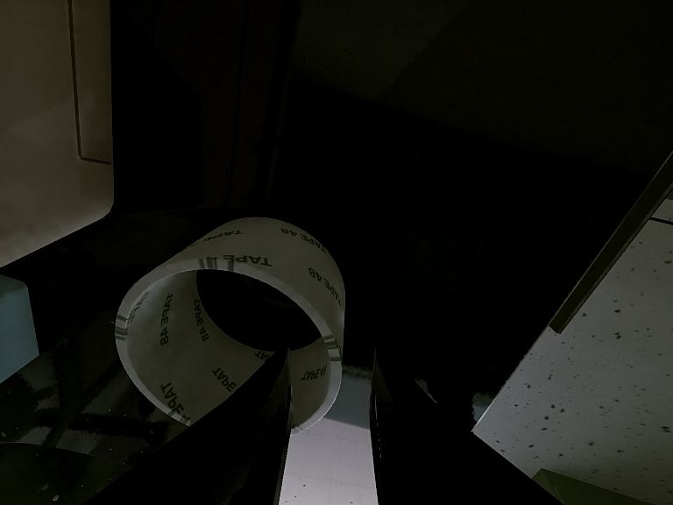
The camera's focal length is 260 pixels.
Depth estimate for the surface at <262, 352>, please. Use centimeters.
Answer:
14.2 centimeters
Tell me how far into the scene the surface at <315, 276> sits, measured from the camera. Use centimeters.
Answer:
9.2 centimeters
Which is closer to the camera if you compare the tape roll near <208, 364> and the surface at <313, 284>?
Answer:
the surface at <313, 284>
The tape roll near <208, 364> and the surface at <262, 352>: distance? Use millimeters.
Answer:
28 millimeters
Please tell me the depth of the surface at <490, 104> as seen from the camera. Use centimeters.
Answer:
9.6 centimeters
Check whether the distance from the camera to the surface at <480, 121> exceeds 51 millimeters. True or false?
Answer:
true
